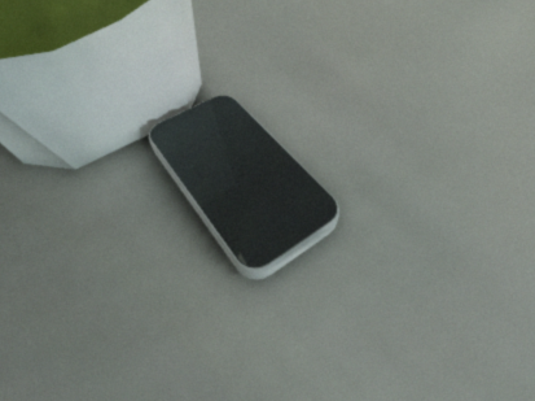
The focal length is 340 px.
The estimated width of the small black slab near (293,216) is 6.2 cm.
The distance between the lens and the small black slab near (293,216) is 17.6 cm.
